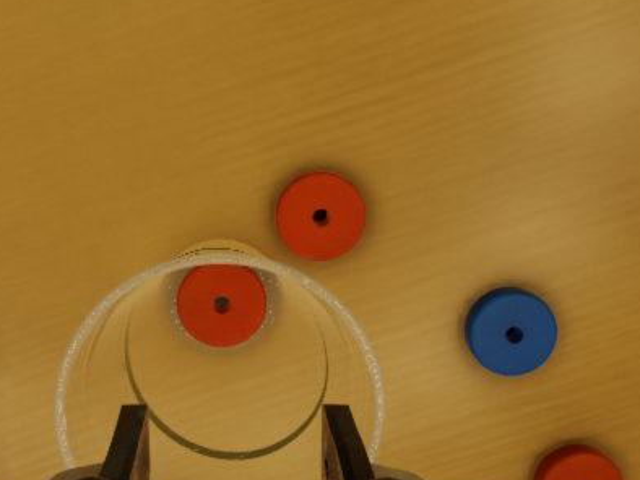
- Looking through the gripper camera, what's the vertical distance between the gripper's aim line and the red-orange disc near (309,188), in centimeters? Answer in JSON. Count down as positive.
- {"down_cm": -4.6}
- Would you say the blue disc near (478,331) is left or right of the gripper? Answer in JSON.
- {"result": "right"}
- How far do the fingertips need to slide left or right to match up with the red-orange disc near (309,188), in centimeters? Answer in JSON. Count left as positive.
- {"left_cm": -3.2}
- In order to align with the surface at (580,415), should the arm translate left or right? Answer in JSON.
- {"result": "right"}
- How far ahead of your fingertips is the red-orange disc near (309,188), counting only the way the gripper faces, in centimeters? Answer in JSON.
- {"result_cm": 11.6}
